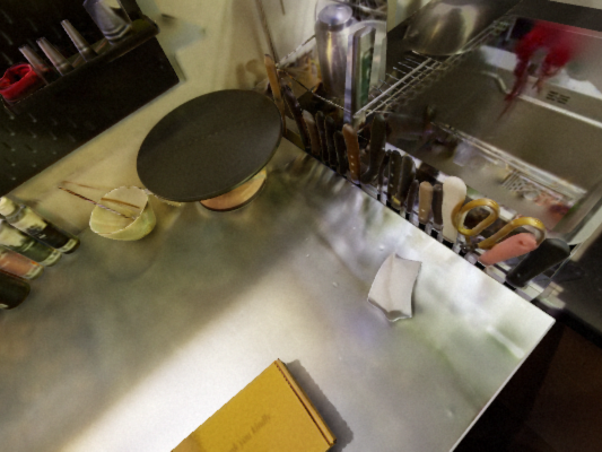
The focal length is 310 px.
What's the distance to the white crumpled paper near (x=391, y=284) from the camera position?
[A] 113 mm
[B] 1023 mm
[C] 236 mm
[D] 491 mm

D

Measure how far the cake turntable near (x=206, y=155) and the white crumpled paper near (x=391, y=284) are from each other.
[A] 255 mm
[B] 397 mm

B

Which one's further back, the light brown knife handle near (x=425, y=211) or the spot at (x=371, y=444)?
[A] the light brown knife handle near (x=425, y=211)
[B] the spot at (x=371, y=444)

A

For the cake turntable near (x=206, y=155) and the red cutter near (x=25, y=86), which is farther from the camera?
[A] the cake turntable
[B] the red cutter

A

Tell me the distance from the viewpoint to the spot at (x=333, y=228).
[A] 1269 mm
[B] 265 mm
[C] 2780 mm
[D] 579 mm

D

